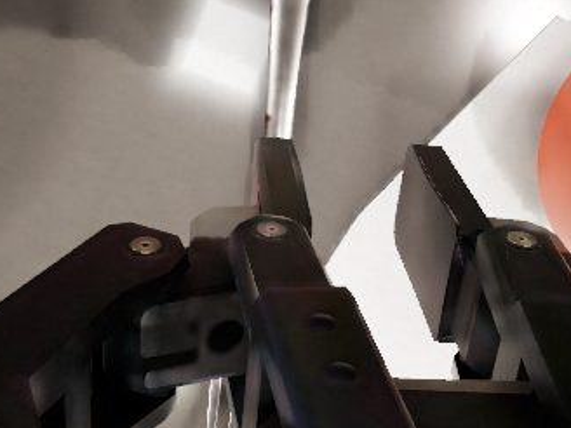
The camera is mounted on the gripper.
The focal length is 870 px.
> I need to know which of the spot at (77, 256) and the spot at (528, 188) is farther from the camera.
the spot at (528, 188)
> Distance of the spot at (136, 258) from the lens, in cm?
around 11.7 cm
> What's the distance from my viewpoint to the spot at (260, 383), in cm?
around 10.4 cm
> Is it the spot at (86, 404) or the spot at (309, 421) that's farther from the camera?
the spot at (86, 404)
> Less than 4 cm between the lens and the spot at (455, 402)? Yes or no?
no
